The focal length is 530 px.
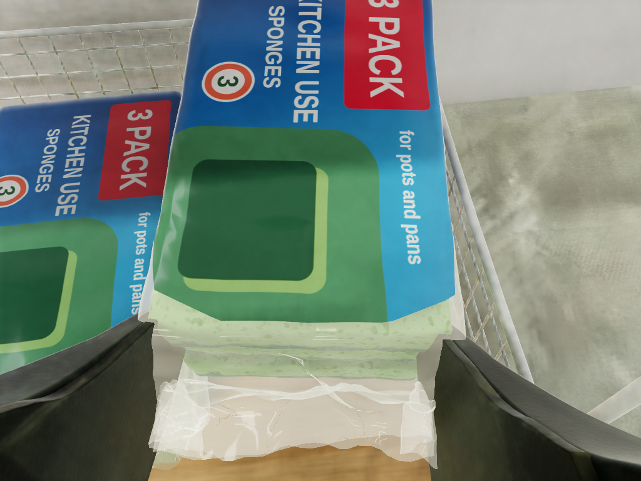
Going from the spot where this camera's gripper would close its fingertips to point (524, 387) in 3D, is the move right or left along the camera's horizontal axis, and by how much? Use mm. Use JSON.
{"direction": "right", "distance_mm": 40}

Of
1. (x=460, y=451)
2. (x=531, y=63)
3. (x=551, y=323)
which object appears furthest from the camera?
(x=531, y=63)

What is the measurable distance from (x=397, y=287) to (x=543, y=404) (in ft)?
0.147

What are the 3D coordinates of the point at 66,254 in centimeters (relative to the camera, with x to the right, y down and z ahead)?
(-8.5, 0.5, 17.6)

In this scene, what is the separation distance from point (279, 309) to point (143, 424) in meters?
0.039

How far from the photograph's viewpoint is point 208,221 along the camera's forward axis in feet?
0.431

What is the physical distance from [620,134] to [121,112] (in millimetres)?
275

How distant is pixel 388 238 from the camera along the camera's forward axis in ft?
0.424

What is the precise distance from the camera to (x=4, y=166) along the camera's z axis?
0.198 metres

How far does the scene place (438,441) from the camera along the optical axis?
0.121m

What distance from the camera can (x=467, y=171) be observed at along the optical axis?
0.294 meters

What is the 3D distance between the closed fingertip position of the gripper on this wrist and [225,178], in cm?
3.8

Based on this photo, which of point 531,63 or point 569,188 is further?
point 531,63

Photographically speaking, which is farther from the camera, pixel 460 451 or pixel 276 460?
pixel 276 460

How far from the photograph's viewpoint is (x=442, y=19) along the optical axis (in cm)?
28.1

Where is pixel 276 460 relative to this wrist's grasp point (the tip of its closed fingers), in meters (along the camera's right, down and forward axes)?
(-0.012, 0.065, 0.053)

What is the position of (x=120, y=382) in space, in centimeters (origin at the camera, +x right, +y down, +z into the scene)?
(-3.9, 2.8, 10.2)

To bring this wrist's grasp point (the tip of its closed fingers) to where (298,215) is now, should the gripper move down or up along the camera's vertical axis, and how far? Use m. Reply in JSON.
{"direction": "up", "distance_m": 0.022}

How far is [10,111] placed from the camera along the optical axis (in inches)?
8.42

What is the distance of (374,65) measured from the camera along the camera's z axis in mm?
154

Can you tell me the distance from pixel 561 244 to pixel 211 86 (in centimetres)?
19.8

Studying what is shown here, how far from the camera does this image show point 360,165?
0.139m

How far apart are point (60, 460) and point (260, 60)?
116 mm

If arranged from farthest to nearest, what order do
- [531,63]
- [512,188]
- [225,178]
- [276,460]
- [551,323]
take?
[531,63], [512,188], [551,323], [276,460], [225,178]

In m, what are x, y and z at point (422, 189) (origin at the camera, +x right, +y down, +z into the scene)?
(0.026, -0.013, 0.136)

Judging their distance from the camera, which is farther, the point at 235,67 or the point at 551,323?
the point at 551,323
